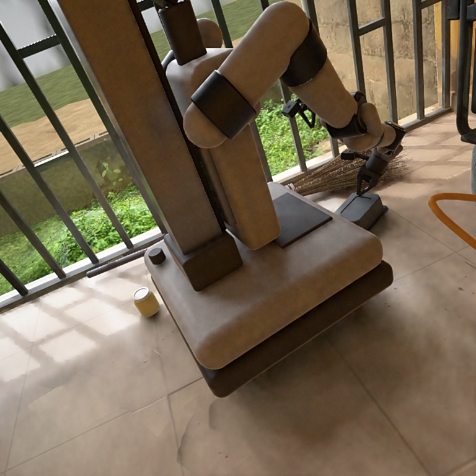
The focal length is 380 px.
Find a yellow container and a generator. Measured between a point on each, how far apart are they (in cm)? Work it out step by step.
Yellow container: at (149, 305), depth ≈ 112.0 cm
Generator: at (468, 7), depth ≈ 82.3 cm
Gap in the image plane ≈ 103.8 cm
Depth gap = 112.0 - 82.3 = 29.7 cm
Total distance = sqrt(gap in the image plane^2 + depth gap^2) = sqrt(103.8^2 + 29.7^2) = 108.0 cm
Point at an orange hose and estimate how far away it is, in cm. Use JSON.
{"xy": [461, 232], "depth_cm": 72.0}
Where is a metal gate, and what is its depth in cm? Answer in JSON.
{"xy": [24, 70], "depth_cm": 107.7}
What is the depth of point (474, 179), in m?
1.002
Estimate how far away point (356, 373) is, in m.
0.795
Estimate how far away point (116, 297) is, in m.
1.272
